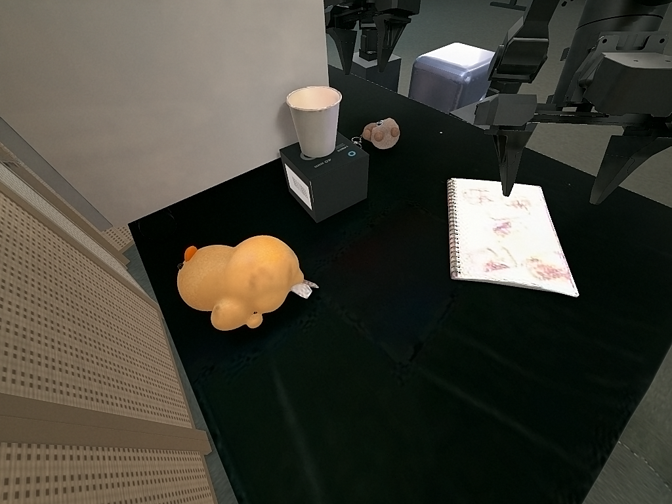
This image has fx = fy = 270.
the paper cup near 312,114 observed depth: 0.35 m
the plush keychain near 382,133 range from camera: 0.53 m
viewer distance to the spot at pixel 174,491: 0.62 m
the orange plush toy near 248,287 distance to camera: 0.30 m
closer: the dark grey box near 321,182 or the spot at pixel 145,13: The spot at pixel 145,13
